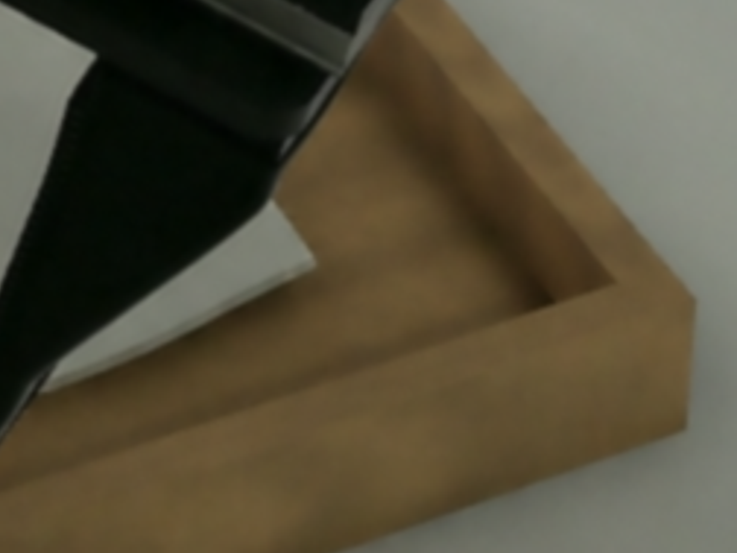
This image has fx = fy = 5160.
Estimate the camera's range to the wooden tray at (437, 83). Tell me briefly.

I'd say 75.9cm.

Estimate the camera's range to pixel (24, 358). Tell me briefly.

I'd say 55.9cm.

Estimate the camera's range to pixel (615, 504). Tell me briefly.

I'd say 72.4cm.

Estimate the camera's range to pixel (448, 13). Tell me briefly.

I'd say 76.5cm.

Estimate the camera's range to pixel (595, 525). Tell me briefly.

I'd say 72.1cm.

